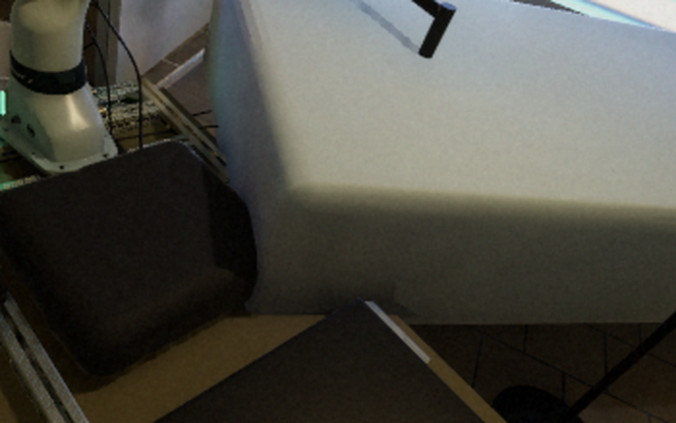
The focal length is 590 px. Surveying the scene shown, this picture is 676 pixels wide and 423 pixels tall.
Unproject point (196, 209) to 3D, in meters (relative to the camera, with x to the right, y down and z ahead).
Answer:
(-0.226, -0.004, 0.912)

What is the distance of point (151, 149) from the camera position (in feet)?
3.214

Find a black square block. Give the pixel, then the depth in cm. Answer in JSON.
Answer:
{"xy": [165, 269], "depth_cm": 80.9}

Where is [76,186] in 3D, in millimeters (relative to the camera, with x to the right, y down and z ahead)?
(-400, -38, 865)

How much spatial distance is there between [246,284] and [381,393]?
24.6cm

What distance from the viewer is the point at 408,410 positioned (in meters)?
0.798

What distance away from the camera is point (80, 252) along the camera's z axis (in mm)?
783

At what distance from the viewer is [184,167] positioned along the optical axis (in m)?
0.973

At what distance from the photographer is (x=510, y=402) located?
1446 mm

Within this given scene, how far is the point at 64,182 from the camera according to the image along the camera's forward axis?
2.830 ft

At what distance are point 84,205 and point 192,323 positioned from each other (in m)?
0.237

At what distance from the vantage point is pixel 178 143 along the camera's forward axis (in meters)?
1.014

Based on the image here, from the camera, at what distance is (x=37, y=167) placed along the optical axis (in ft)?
3.146
